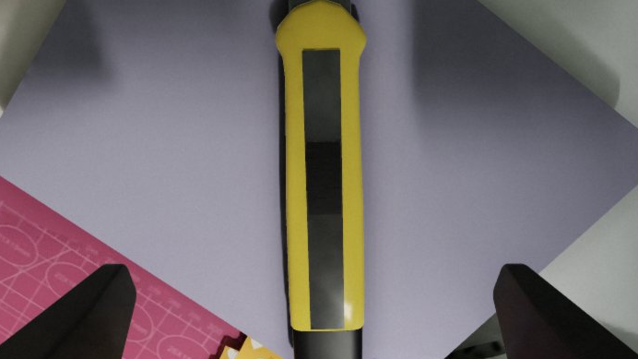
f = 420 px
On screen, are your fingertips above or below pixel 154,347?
Above.
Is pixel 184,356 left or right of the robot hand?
Left.
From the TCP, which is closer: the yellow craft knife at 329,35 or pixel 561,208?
The yellow craft knife at 329,35.
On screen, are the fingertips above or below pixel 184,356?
Above.
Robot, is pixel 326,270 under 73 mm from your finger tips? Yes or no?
Yes.
